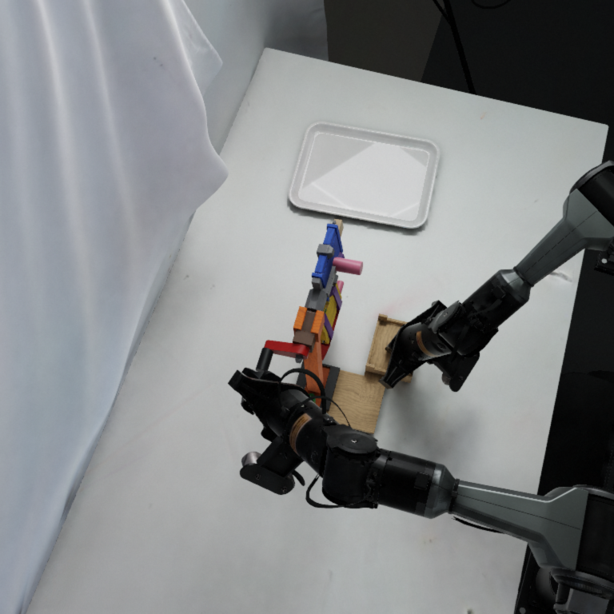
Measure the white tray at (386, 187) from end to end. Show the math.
True size: about 26.0 cm
Opposite edges: (297, 161), (434, 186)
Apparent size = sqrt((434 - 297)^2 + (186 - 161)^2) = 139 px
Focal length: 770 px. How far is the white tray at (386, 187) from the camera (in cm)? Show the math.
Depth = focal length * true size / apparent size = 770 * 26.0 / 139 = 144.0 cm
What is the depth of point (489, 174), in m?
1.443
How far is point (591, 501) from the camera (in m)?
0.769
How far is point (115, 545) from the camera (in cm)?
121.2
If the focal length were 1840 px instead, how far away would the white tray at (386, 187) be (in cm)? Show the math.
Depth = focal length * true size / apparent size = 1840 * 26.0 / 139 = 344.2 cm
